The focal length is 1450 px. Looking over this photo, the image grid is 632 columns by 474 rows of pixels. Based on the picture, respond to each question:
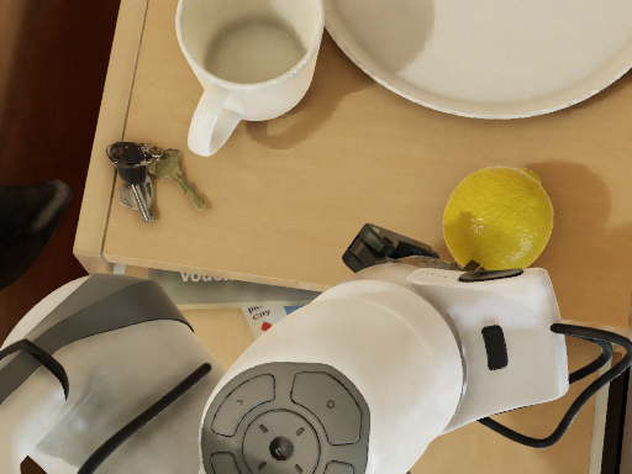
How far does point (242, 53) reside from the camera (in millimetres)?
999

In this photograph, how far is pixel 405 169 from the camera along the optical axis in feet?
3.235

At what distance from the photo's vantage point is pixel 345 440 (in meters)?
0.578

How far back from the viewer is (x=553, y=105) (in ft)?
3.200

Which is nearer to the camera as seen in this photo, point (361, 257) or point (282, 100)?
point (361, 257)

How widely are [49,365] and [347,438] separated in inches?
5.08

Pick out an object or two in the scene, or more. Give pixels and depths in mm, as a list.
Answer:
- white mug [274,72]: 996 mm
- yellow fruit [503,220]: 906 mm

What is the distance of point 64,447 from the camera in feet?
2.138

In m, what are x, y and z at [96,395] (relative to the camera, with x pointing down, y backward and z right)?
(0.070, -0.643, -0.097)

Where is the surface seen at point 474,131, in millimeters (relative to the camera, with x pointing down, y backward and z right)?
(-72, -992, 108)

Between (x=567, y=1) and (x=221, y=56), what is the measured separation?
24.1 cm

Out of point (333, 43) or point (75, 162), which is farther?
point (75, 162)

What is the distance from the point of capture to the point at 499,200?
0.909m

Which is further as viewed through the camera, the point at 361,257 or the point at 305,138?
the point at 305,138

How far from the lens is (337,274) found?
970 mm

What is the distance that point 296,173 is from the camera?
3.235 ft

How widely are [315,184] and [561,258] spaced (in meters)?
0.172

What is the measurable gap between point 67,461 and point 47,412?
0.071 meters
